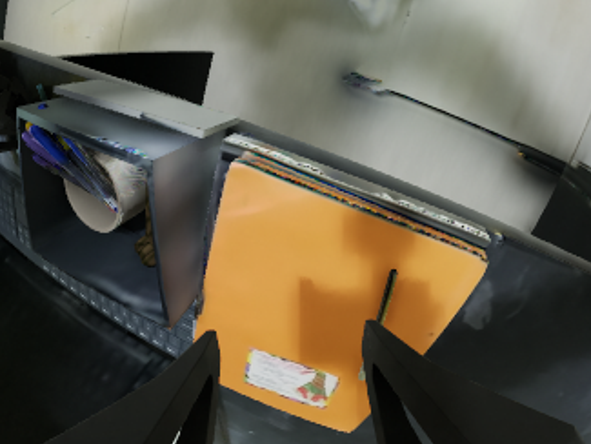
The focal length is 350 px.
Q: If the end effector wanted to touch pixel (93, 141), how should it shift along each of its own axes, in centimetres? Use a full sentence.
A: Measured from the fingertips in the gripper frame, pixel (93, 141) lies 13.1 cm to the left, 4.4 cm up and 12.6 cm forward.
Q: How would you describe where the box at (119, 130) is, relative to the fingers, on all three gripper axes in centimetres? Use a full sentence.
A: To bring the fingertips to the box, the gripper must move 12.3 cm to the left, 4.6 cm up and 15.1 cm forward.
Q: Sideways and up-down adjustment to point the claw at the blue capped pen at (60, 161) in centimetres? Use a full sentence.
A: To face the blue capped pen at (60, 161) head-on, the hand should translate 20.2 cm to the left and 1.8 cm up.
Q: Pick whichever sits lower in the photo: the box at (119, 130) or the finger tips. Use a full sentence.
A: In the photo, the finger tips appear lower than the box at (119, 130).
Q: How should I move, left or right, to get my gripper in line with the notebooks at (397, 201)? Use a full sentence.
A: The lateral correction needed for the notebooks at (397, 201) is to the right.
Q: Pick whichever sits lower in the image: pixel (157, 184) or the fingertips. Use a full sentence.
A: In the image, the fingertips appear lower than pixel (157, 184).
